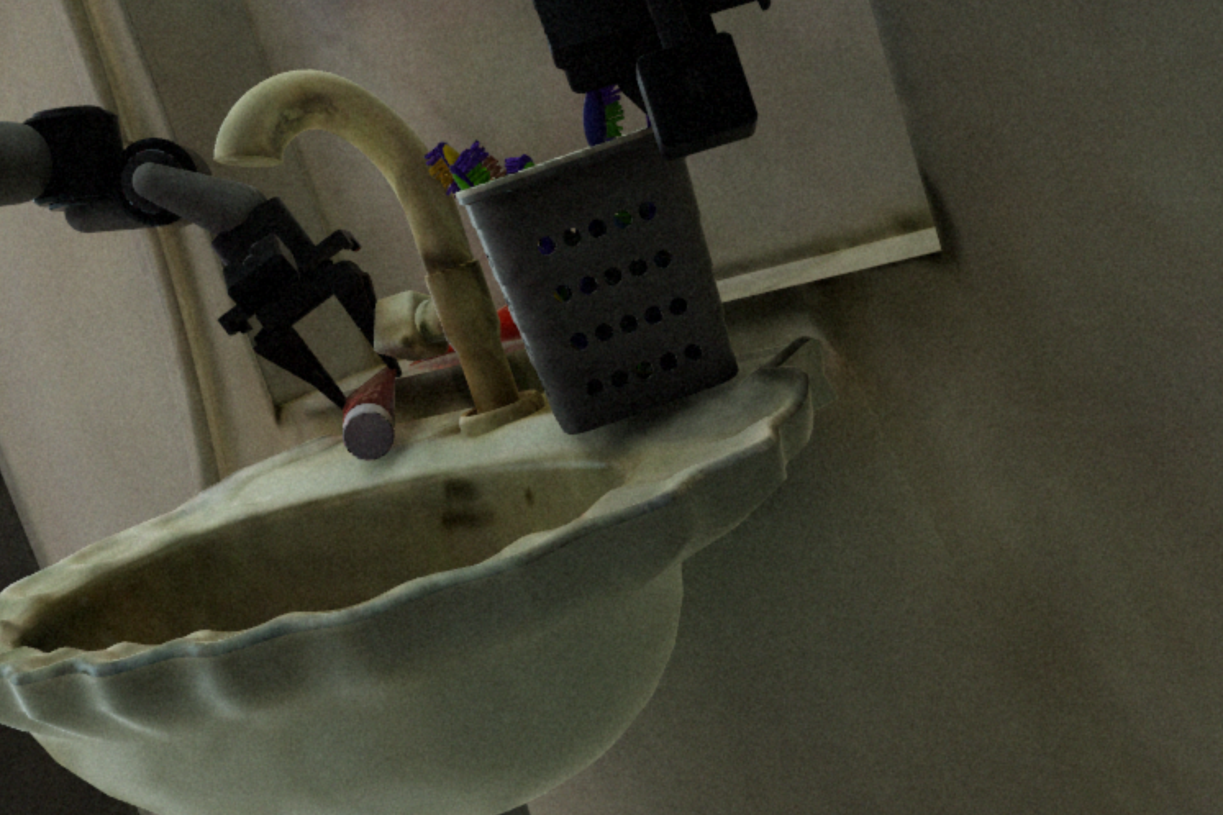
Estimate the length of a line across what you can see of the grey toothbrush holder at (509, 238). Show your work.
Actual size ≈ 13.2 cm
Opposite edges: (563, 155), (651, 407)
Size in pixels = sqrt((651 - 563)^2 + (407 - 155)^2) = 267 px
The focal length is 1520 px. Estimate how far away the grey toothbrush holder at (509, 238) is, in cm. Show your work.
Depth = focal length * actual size / size in pixels = 1520 * 13.2 / 267 = 75.1 cm
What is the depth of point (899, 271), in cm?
77.4
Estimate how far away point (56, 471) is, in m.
1.37
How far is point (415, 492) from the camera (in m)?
0.91
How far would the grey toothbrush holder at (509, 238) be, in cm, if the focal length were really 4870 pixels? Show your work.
Depth = focal length * actual size / size in pixels = 4870 * 13.2 / 267 = 240.8 cm
